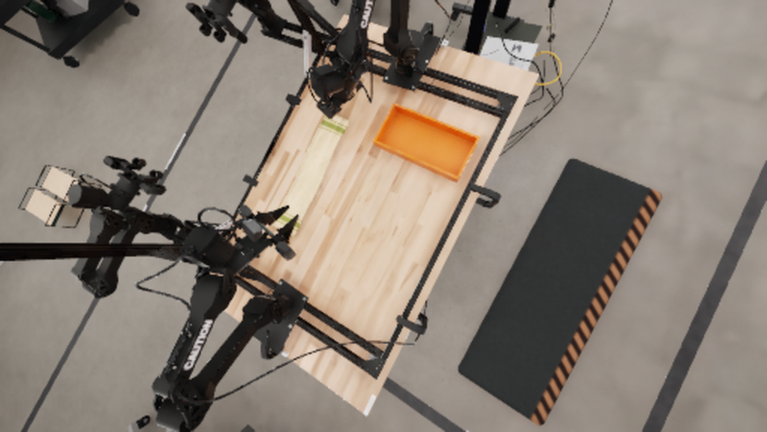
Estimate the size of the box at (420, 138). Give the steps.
True span: about 31.4 cm
Endpoints: (383, 121), (468, 160)
Apparent span = sqrt((468 - 383)^2 + (160 - 121)^2) = 94 px
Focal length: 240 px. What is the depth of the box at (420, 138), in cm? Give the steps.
Depth = focal length * true span / apparent span = 240 * 31.4 / 94 = 80.2 cm
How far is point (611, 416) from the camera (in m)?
1.31
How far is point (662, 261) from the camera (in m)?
1.35
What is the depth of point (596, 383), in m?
1.34
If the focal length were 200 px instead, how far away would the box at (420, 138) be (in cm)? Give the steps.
Depth = focal length * true span / apparent span = 200 * 31.4 / 94 = 66.8 cm
